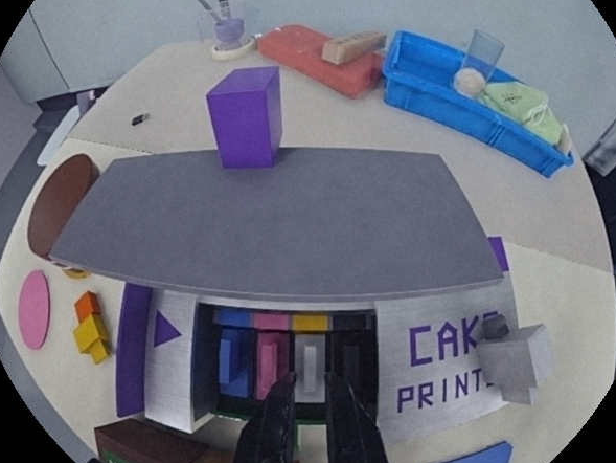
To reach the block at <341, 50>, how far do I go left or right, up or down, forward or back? 4.3 cm to the right, 29.5 cm up and 22.1 cm forward.
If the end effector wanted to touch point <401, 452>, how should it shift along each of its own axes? 7.8 cm to the right, 13.7 cm down and 2.2 cm forward.
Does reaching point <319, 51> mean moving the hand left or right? Right.
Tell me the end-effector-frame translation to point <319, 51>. 1.2 cm to the right, 32.2 cm up and 26.5 cm forward.
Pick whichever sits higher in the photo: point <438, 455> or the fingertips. The fingertips.
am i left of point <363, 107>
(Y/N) Y.
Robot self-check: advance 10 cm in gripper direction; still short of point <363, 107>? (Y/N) Y.
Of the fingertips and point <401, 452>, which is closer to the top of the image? The fingertips.
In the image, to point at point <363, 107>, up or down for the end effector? Up.
